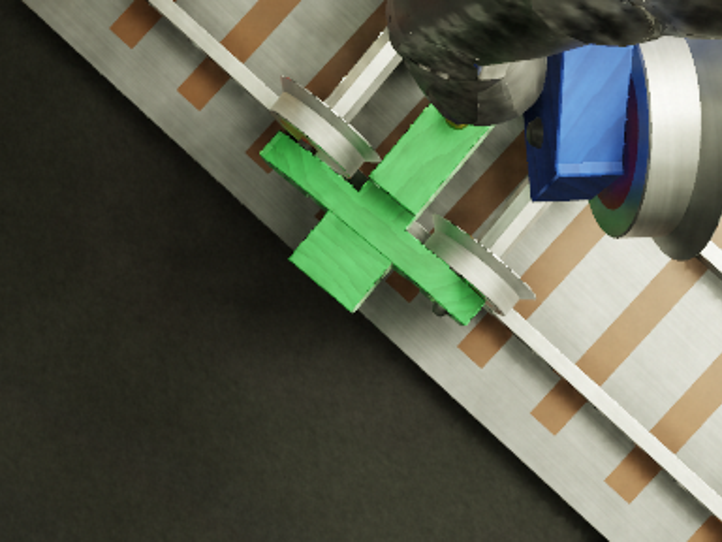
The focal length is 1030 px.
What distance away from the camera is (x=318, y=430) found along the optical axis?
31.4 cm

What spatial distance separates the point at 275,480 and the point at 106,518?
0.054 meters

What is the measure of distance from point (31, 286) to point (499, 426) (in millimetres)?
150

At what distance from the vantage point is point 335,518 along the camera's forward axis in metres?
0.313

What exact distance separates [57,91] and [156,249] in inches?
2.35

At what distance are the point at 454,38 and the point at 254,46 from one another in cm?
21.1

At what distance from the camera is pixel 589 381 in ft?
0.985

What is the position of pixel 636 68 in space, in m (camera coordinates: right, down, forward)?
(0.035, -0.026, 0.133)

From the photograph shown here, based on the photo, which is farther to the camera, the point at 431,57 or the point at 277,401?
the point at 277,401

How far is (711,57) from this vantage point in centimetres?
12.9

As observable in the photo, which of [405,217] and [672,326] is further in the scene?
[672,326]

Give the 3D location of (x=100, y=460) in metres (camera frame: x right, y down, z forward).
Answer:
(-0.080, 0.058, 0.316)

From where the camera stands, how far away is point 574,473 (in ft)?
1.003

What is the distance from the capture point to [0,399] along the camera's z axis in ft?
1.042

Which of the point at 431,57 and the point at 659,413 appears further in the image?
the point at 659,413

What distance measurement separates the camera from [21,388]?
0.318m

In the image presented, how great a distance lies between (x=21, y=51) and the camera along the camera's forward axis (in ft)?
1.062
